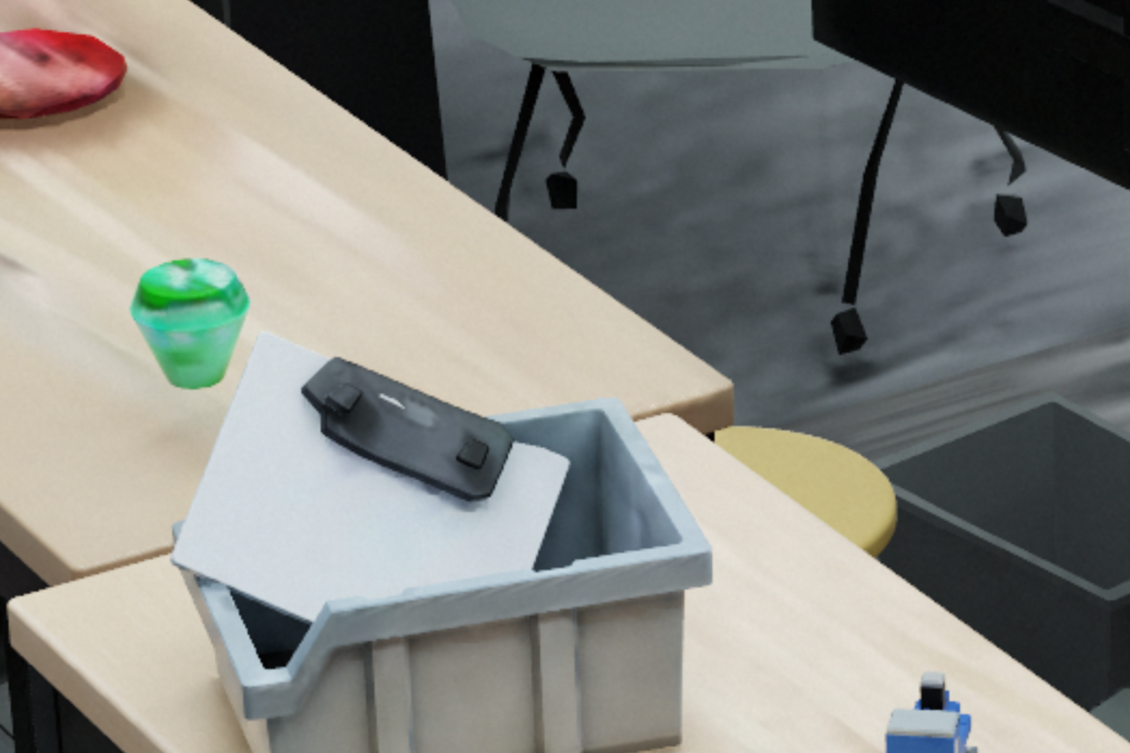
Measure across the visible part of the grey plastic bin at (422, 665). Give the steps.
Actual span: about 36.1 cm
Edges: (232, 709), (703, 535)
Span in pixels = sqrt((703 - 232)^2 + (709 - 535)^2) = 502 px
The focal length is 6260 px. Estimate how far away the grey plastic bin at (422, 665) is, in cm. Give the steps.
Depth = focal length * actual span / span in pixels = 6260 * 36.1 / 502 = 450.2 cm
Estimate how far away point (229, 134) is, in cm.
563.0
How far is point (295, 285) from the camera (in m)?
5.33
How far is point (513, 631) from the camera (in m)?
4.49
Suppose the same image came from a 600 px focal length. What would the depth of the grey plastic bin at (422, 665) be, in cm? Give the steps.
Depth = focal length * actual span / span in pixels = 600 * 36.1 / 502 = 43.1 cm
